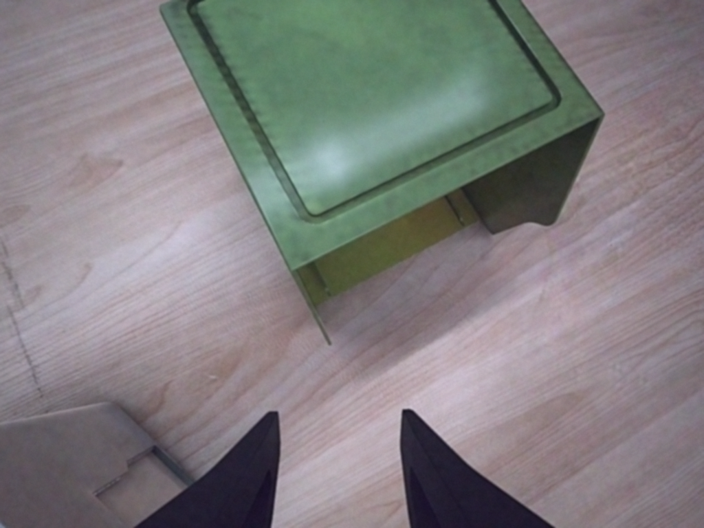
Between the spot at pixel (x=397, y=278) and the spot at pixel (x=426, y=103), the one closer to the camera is the spot at pixel (x=426, y=103).
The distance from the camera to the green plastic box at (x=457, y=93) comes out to 14.4 centimetres.
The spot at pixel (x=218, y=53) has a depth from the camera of 14.5 centimetres.
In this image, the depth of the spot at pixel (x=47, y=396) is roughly 22.8 centimetres.
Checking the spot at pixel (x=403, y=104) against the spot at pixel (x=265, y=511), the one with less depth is the spot at pixel (x=265, y=511).
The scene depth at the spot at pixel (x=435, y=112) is 14.2 centimetres.
